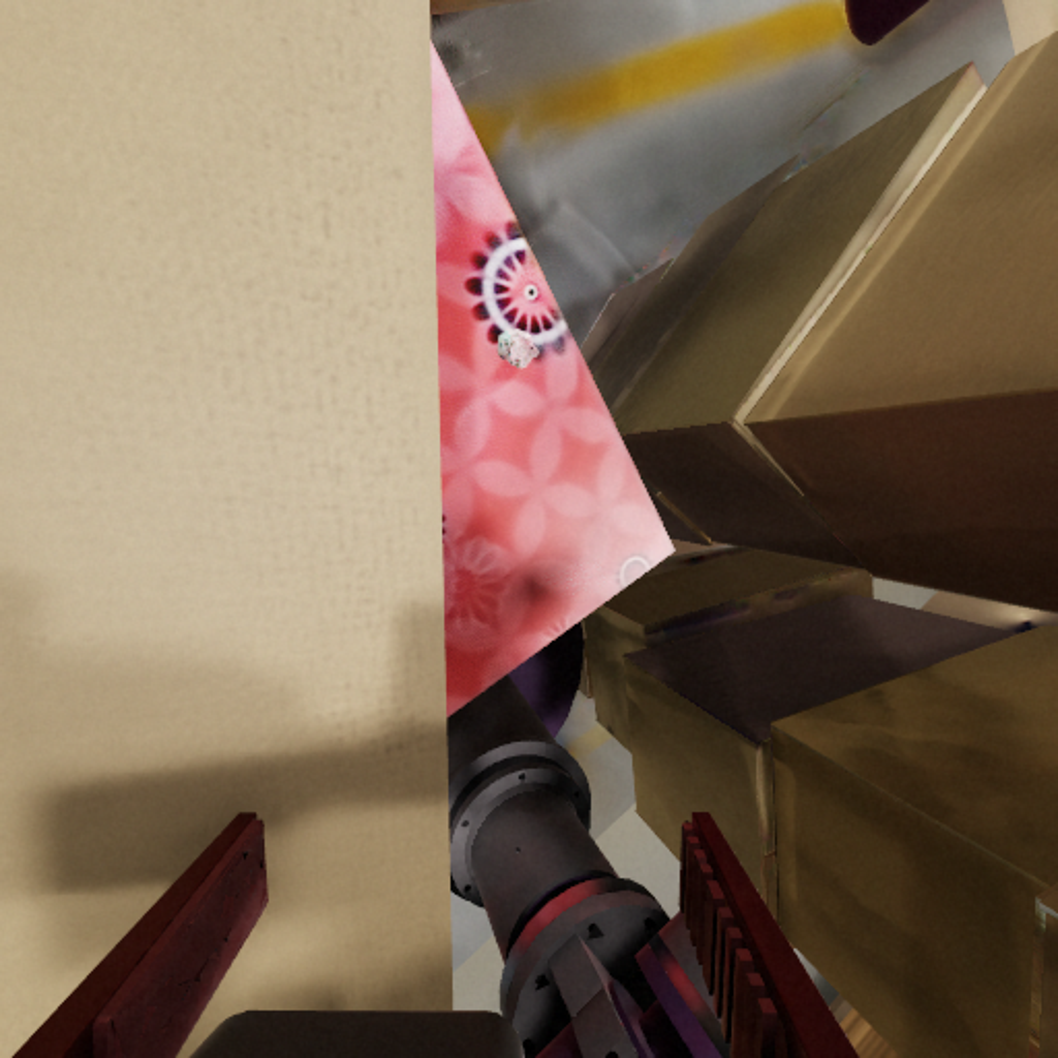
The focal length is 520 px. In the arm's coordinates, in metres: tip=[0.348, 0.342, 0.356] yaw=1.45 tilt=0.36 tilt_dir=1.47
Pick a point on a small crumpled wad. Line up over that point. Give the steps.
Small crumpled wad: pixel (521, 356)
Going straight down, the gripper lands at: (377, 587)
Gap right in the picture ≈ 0.106 m
Gap up in the picture ≈ 0.172 m
Picture right, in the arm's axes = (cos(yaw), sin(yaw)) = (cos(1.45), sin(1.45)) = (0.121, 0.993)
Picture up, in the arm's axes = (-sin(yaw), cos(yaw)) = (-0.993, 0.121)
Move = gap right × picture right + gap up × picture up = 0.106 × (0.121, 0.993) + 0.172 × (-0.993, 0.121) = (-0.158, 0.126) m
New position = tip + move = (0.348, 0.342) + (-0.158, 0.126) = (0.190, 0.468) m
Length of the move = √((-0.158)² + 0.126²) = 0.202 m
Already lined up (within 0.02 m)? 0.202 ≥ 0.02, so no
